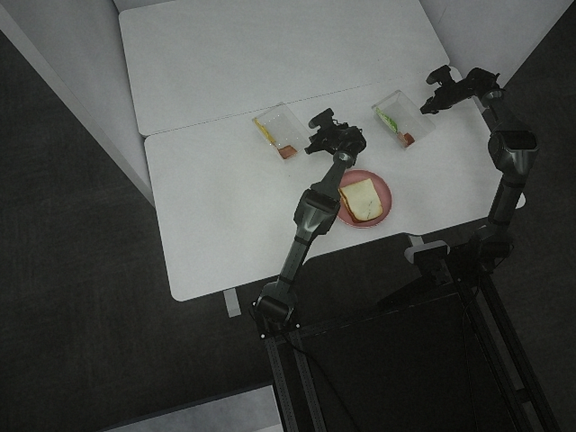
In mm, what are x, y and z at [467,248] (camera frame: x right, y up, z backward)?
(521, -95, -1136)

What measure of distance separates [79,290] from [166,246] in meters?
0.978

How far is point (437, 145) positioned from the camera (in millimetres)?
1383

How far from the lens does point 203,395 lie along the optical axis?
5.842ft

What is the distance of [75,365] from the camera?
5.962ft

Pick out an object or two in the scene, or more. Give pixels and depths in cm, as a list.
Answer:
- bread slice [372,208]: 125.4 cm
- clear box [299,135]: 138.6 cm

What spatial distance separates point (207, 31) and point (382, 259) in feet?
4.348

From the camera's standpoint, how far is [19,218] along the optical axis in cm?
205.9

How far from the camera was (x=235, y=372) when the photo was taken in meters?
1.815

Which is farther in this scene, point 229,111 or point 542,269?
point 542,269

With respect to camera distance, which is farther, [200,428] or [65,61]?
[200,428]

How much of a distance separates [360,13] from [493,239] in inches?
42.16

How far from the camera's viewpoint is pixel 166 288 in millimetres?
1943

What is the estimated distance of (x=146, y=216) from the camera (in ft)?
6.791

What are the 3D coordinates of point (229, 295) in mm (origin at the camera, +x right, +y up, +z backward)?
(-282, -387, -1905)

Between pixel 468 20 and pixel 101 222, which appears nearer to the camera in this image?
pixel 468 20

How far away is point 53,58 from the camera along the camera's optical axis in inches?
30.46

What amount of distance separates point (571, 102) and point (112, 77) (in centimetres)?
252.0
